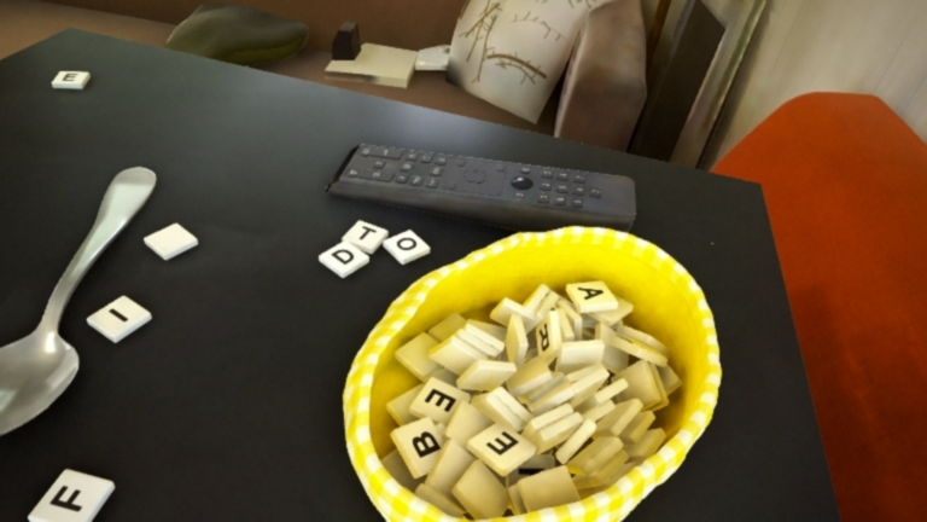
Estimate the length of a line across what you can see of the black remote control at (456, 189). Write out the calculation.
Physical span ≈ 17.3 cm
Endpoints: (334, 174), (636, 212)
Apparent span = √((636 - 334)² + (212 - 174)²) = 304 px
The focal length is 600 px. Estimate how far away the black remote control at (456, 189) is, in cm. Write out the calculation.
Distance = focal length × physical span / apparent span = 600 × 17.3 / 304 = 34.1 cm
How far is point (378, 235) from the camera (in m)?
0.331
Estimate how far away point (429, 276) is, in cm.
24.7
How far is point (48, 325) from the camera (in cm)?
25.7
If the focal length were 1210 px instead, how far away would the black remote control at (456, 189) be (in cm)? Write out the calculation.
Distance = focal length × physical span / apparent span = 1210 × 17.3 / 304 = 68.9 cm
